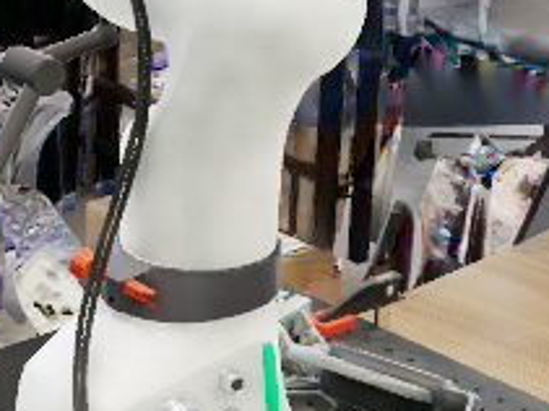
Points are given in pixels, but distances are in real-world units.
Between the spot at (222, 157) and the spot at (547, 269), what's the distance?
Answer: Approximately 0.85m.
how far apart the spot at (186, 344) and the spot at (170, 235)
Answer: About 0.08m apart.
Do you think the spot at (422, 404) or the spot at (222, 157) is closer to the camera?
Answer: The spot at (222, 157) is closer to the camera.
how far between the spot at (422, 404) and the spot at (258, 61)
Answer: Somewhere around 0.40m.
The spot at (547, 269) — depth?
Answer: I'd say 1.98m.
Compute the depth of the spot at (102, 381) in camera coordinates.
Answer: It's about 1.23m away.
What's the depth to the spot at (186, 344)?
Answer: About 1.24m.
